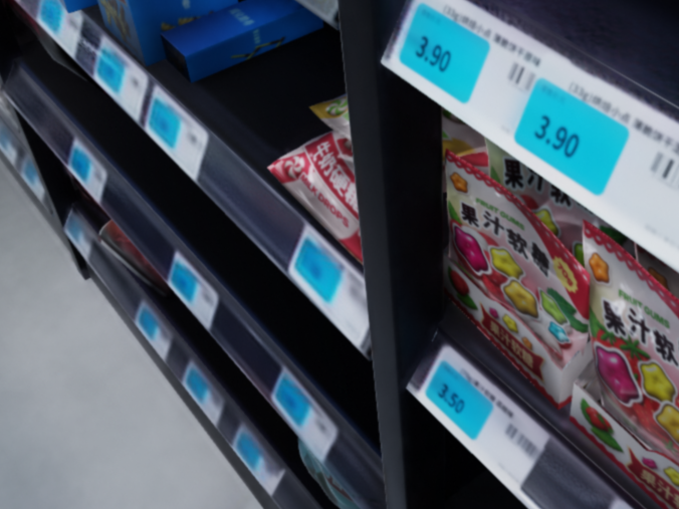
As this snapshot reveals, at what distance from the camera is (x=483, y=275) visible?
0.46 metres

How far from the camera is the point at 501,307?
470 mm

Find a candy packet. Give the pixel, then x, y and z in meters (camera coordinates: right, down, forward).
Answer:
(537,290), at (0.093, 0.017, 0.430)

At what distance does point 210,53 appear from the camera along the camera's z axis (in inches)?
27.47

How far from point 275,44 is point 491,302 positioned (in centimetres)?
33.8

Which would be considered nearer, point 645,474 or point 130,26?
point 645,474

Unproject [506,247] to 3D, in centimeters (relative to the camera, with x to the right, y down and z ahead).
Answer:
(7.8, -0.3, 42.6)

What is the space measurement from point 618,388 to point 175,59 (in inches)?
17.36

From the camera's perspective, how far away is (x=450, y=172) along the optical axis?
1.424ft

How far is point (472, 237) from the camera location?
0.45m

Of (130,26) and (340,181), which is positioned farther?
(130,26)

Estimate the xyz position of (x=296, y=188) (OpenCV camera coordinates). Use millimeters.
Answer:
(-25, -39, 552)

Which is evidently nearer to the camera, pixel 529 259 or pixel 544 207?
pixel 529 259

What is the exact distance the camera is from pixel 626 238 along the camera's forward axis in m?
0.43

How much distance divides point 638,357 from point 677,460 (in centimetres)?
6.5

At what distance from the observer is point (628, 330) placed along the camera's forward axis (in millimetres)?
385

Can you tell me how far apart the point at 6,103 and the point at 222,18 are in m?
0.81

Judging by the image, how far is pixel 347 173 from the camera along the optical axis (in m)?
0.53
